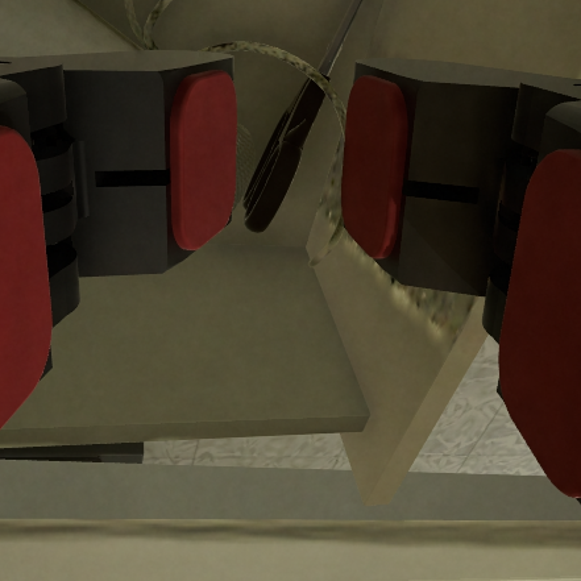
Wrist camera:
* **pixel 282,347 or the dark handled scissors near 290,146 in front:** dark handled scissors near 290,146
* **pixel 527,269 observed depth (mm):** 81
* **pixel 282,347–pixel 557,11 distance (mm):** 210
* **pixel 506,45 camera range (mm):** 248
